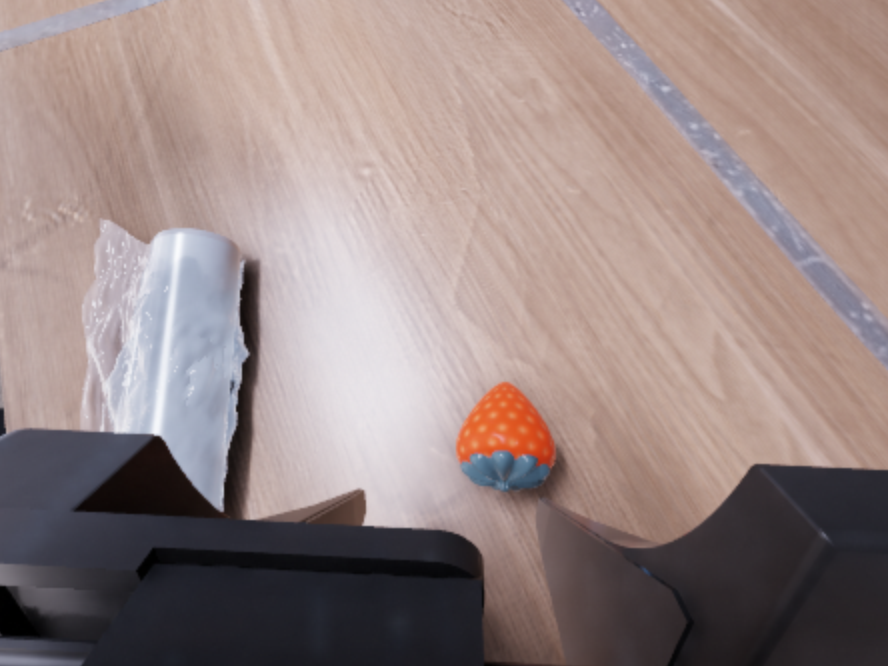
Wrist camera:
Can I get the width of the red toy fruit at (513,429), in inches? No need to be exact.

2 in

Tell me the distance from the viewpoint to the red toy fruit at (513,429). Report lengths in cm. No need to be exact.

17 cm

